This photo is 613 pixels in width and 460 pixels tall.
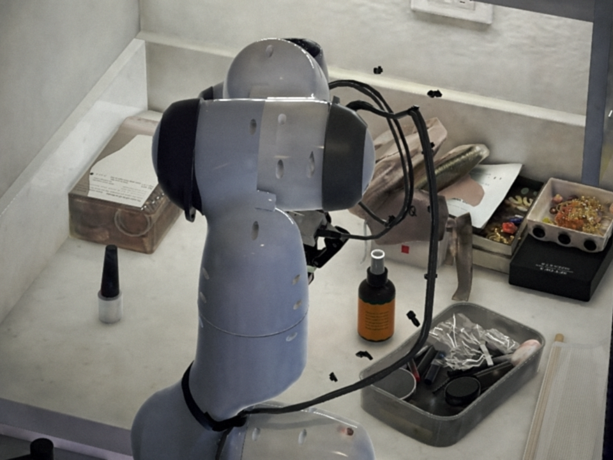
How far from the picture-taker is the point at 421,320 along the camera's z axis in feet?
10.879

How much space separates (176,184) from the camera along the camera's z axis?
2514mm

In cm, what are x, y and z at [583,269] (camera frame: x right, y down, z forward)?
(36.1, 5.1, 335.2)

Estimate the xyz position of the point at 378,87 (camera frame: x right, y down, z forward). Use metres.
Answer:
(0.098, -0.193, 3.498)

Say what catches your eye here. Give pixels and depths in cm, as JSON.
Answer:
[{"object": "brownish plastic box", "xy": [158, 225], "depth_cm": 341.9}, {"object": "grey bin", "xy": [423, 425], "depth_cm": 309.9}]

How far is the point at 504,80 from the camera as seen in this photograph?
345.0 centimetres

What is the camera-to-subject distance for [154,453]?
2.639 meters

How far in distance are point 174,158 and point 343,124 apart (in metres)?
0.168

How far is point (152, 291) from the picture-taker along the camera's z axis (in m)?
3.365

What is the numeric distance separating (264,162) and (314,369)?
0.775 m

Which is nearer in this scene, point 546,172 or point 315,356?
point 315,356

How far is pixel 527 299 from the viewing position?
335.4cm

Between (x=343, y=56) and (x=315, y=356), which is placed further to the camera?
(x=343, y=56)

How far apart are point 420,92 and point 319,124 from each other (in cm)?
98.8

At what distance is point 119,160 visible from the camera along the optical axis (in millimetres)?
3484

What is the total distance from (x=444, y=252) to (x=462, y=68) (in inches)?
9.98

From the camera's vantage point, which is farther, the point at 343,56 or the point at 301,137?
the point at 343,56

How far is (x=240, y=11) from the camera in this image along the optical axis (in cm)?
353.9
